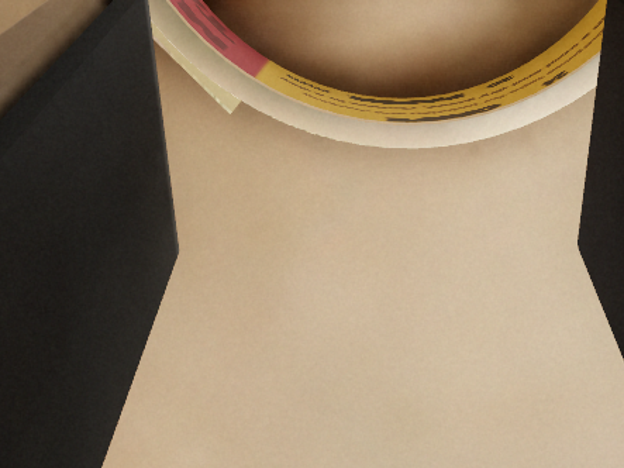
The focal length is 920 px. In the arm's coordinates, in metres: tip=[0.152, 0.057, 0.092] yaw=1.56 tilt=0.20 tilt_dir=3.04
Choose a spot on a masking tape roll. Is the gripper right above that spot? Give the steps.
Masking tape roll: at (413, 120)
Where the gripper would land: (370, 62)
Error right in the picture ≈ 0.006 m
Error up in the picture ≈ -0.006 m
Picture right, in the arm's axes = (cos(yaw), sin(yaw)) = (cos(1.56), sin(1.56)) = (0.011, 1.000)
Picture up, in the arm's axes = (-sin(yaw), cos(yaw)) = (-1.000, 0.011)
Move = error right × picture right + error up × picture up = 0.006 × (0.011, 1.000) + (-0.006) × (-1.000, 0.011) = (0.006, 0.006) m
Goal = tip + move = (0.152, 0.057) + (0.006, 0.006) = (0.158, 0.063) m
Distance to move = √(0.006² + 0.006²) = 0.008 m
Lined up (within 0.02 m)? 0.008 < 0.02, so yes
